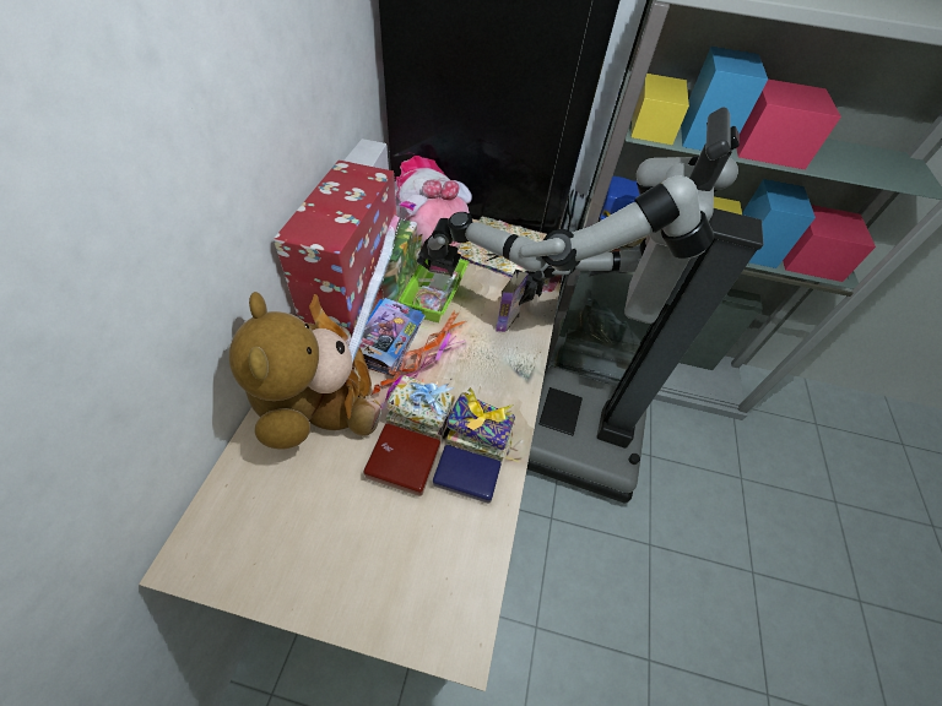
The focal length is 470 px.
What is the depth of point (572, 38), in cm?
128.2
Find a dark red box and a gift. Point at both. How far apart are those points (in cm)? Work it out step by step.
Dark red box: pixel (398, 447), depth ≈ 114.3 cm
Gift: pixel (410, 400), depth ≈ 117.1 cm
Gap in the image plane ≈ 11.7 cm
Depth gap = 117.1 - 114.3 = 2.8 cm
Distance = sqrt(gap in the image plane^2 + depth gap^2) = sqrt(11.7^2 + 2.8^2) = 12.0 cm
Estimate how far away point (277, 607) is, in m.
0.954
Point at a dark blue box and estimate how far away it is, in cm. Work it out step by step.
Location: (465, 476)
Opposite edges: (438, 464), (496, 483)
Apparent size = sqrt((496 - 438)^2 + (483 - 464)^2) = 61 px
True size ≈ 14.7 cm
Distance from the camera = focal length * true size / apparent size = 470 * 14.7 / 61 = 113.3 cm
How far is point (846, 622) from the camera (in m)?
1.746
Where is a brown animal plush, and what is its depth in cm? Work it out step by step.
Location: (319, 376)
Opposite edges: (240, 386), (350, 350)
Apparent size = sqrt((350 - 240)^2 + (386 - 350)^2) = 116 px
True size ≈ 24.3 cm
Distance from the camera = focal length * true size / apparent size = 470 * 24.3 / 116 = 98.5 cm
